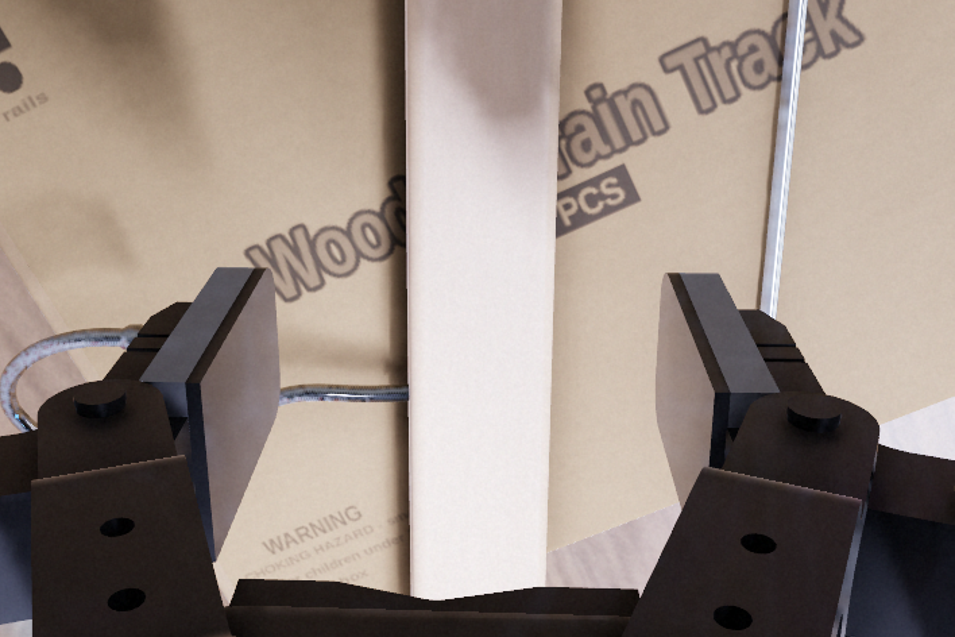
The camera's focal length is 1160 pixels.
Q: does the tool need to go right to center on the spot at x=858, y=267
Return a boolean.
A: true
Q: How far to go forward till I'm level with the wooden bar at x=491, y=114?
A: about 0.046 m
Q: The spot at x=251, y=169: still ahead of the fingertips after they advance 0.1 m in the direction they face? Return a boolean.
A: false
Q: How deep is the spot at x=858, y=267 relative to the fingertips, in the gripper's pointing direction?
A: about 0.060 m
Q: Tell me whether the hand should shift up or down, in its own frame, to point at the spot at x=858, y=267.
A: down
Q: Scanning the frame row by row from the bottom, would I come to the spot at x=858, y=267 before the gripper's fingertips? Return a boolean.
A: false
